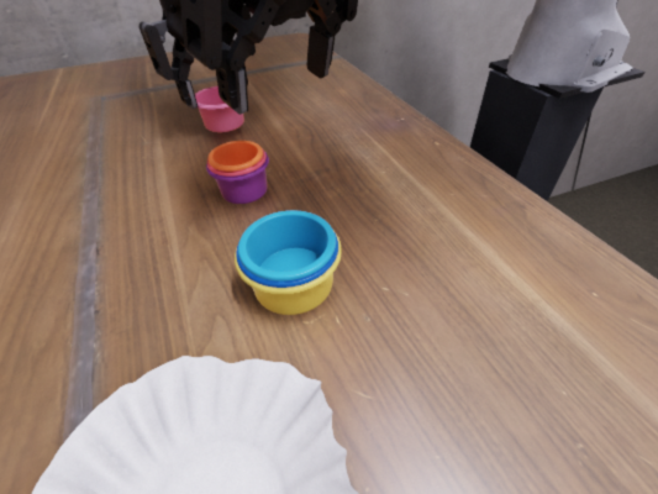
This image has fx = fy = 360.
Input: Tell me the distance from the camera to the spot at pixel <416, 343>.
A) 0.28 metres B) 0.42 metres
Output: A)
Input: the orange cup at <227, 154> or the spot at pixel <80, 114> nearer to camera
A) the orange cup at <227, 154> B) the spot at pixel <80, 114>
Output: A)
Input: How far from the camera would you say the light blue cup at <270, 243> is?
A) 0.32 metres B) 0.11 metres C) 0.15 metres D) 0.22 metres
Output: A)
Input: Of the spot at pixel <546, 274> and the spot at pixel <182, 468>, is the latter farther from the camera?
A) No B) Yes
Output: A)
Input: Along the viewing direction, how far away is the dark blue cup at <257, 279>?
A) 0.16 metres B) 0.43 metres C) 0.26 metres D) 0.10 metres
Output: C)
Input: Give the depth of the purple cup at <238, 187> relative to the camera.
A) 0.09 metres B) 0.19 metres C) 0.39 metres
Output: C)
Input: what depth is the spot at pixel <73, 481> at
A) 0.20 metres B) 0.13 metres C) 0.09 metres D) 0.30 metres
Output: A)
